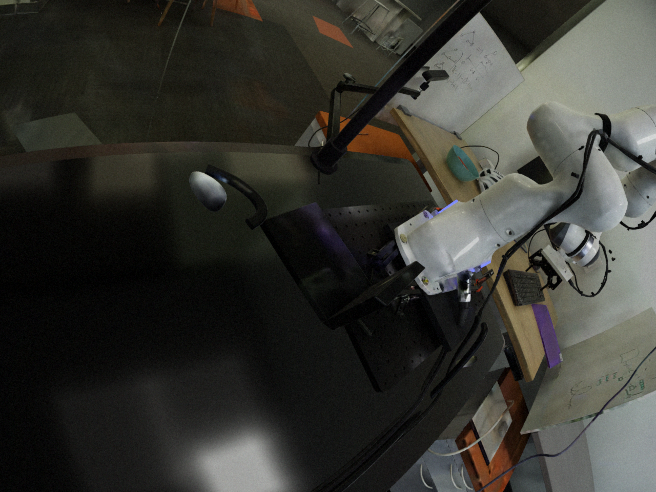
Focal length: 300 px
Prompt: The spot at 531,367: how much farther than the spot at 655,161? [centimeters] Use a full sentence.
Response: In this image, the spot at 531,367 is behind the spot at 655,161 by roughly 46.2 cm.

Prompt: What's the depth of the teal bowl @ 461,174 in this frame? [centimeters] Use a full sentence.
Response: Looking through the camera, the teal bowl @ 461,174 is about 110.1 cm away.

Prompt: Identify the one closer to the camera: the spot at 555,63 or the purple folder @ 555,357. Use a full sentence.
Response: For the spot at 555,63 versus the purple folder @ 555,357, closer to the camera is the purple folder @ 555,357.

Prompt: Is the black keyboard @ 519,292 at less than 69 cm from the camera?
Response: no

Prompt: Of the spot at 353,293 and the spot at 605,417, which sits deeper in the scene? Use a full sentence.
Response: For the spot at 353,293 versus the spot at 605,417, the deeper object is the spot at 605,417.

